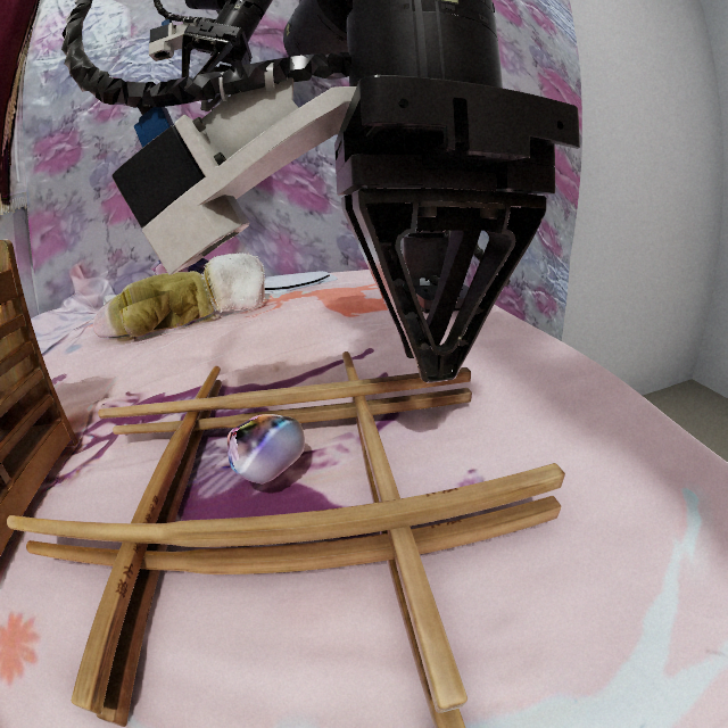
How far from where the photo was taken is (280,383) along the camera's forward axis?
9.65 inches

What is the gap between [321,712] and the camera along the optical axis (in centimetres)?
6.7

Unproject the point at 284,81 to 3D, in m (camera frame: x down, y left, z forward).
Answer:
(-0.099, 0.028, 0.100)

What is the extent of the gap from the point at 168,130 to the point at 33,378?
164 millimetres

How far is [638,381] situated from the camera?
126.0 centimetres

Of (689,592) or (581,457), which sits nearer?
(689,592)

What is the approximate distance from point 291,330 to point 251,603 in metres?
0.274

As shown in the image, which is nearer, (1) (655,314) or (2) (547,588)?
(2) (547,588)

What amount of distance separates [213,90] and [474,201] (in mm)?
95

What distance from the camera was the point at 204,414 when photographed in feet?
0.653

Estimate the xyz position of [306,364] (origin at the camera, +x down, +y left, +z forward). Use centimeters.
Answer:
(0.0, 4.3, 27.6)

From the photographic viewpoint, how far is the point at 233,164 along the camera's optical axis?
0.096 meters

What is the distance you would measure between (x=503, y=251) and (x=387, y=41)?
0.264ft

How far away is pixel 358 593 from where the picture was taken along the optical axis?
102 mm

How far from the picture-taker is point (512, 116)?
0.074 meters

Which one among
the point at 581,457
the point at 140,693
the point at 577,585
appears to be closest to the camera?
the point at 140,693

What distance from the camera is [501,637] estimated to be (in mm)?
83

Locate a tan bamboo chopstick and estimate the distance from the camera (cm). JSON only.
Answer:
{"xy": [443, 679], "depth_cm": 5.8}
